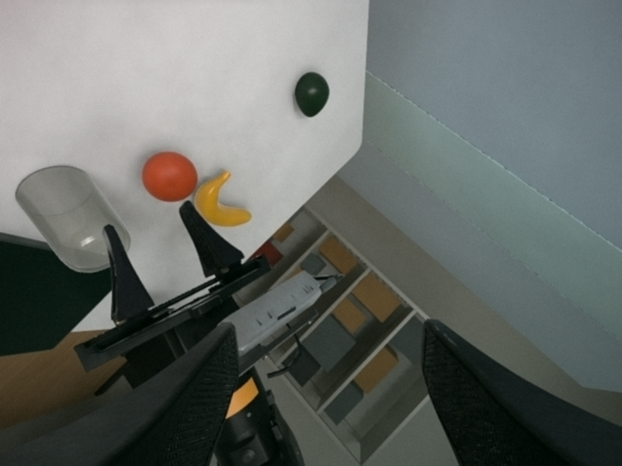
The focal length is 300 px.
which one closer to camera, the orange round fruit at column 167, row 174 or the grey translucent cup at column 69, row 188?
grey translucent cup
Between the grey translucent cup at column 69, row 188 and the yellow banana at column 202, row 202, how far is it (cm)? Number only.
19.5
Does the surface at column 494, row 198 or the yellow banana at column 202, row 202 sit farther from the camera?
surface at column 494, row 198
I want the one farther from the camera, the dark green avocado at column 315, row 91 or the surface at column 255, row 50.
dark green avocado at column 315, row 91
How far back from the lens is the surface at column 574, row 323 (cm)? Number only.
99.9
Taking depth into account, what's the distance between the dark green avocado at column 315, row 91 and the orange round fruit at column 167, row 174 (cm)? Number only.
25.9
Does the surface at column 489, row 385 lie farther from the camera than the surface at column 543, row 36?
no
